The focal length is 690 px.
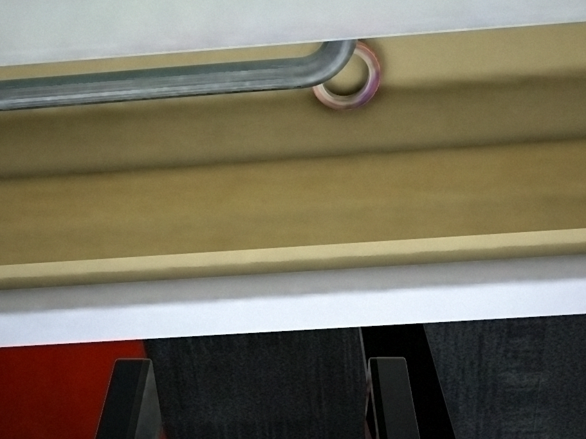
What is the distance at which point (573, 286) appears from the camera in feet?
0.939

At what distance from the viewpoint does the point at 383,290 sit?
28.9cm

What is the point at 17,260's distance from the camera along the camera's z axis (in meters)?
0.307

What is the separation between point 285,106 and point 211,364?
894mm

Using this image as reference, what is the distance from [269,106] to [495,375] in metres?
0.967

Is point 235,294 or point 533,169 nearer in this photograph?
point 235,294

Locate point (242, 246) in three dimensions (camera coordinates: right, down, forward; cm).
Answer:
(-2.2, 1.2, 30.3)

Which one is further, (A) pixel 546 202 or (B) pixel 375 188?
(B) pixel 375 188

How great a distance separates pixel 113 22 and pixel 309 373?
114.5 centimetres

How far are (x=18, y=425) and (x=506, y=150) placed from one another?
1.160 m

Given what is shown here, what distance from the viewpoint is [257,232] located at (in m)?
0.312

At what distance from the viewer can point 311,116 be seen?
371mm

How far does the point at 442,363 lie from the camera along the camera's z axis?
1191 mm

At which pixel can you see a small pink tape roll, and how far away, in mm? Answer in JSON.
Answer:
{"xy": [366, 51], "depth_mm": 346}

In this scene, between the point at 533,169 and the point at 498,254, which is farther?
the point at 533,169

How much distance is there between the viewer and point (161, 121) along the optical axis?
1.225ft

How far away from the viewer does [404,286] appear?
0.289 m

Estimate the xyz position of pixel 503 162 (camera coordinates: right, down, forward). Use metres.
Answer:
(0.108, -0.029, 0.356)
